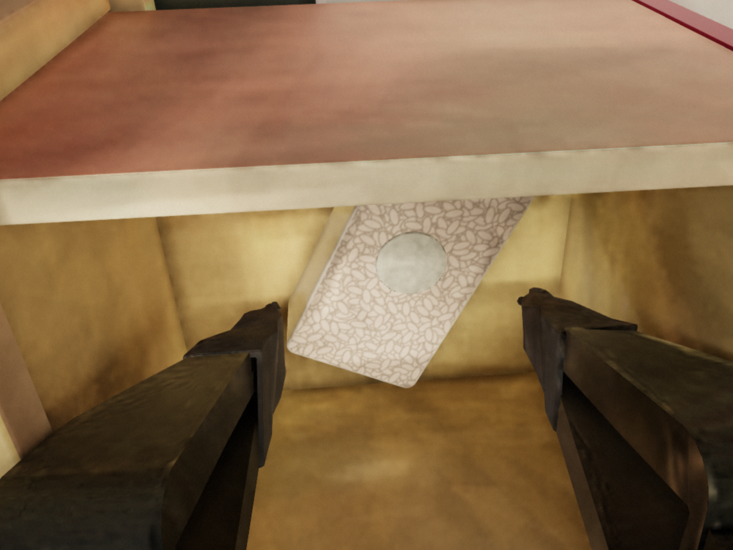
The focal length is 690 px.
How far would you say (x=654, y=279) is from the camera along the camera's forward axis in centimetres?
13.5

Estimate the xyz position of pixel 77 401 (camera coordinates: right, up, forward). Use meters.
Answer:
(-0.048, -0.021, 0.114)

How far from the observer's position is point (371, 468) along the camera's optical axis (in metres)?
0.180

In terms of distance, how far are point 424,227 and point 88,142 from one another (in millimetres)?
86

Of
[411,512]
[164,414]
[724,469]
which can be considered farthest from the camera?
[411,512]

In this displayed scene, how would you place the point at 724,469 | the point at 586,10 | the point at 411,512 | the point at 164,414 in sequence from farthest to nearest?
the point at 411,512, the point at 586,10, the point at 164,414, the point at 724,469

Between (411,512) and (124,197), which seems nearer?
(124,197)

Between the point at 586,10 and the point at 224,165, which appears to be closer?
the point at 224,165

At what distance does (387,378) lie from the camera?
0.594 ft

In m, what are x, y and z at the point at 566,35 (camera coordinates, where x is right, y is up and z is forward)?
(0.036, 0.043, 0.124)

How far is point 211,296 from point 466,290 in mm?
69

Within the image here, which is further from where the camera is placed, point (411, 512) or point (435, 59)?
point (411, 512)

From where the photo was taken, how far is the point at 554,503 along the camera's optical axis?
168 millimetres

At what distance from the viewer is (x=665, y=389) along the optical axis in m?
0.090

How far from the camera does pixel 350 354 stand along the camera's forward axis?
17.6 cm

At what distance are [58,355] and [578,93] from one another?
87 millimetres

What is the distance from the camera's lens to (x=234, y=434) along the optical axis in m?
0.128

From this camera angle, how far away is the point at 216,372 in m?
0.114

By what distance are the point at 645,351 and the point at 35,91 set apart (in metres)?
0.101

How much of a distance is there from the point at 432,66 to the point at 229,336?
0.062 metres

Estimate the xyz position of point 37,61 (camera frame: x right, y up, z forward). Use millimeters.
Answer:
(-54, 35, 114)

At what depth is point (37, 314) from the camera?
0.102 m

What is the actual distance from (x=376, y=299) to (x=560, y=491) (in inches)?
2.62
